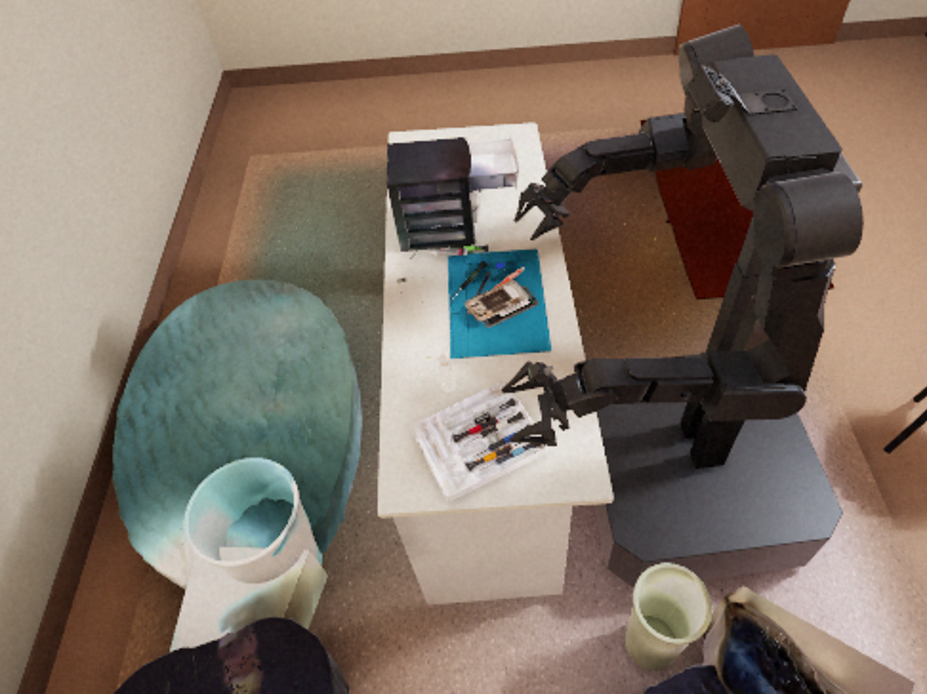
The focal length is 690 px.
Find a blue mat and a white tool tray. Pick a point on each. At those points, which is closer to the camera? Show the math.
Blue mat: at (512, 334), depth ~ 158.7 cm
White tool tray: at (454, 416), depth ~ 144.1 cm
Compare the depths: 144.1 < 158.7
Closer: white tool tray
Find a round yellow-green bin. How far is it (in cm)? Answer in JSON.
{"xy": [657, 614], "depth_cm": 185.2}
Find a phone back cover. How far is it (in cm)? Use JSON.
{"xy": [508, 298], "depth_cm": 164.3}
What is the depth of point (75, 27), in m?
2.229
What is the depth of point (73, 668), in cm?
185.9
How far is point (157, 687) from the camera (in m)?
1.578
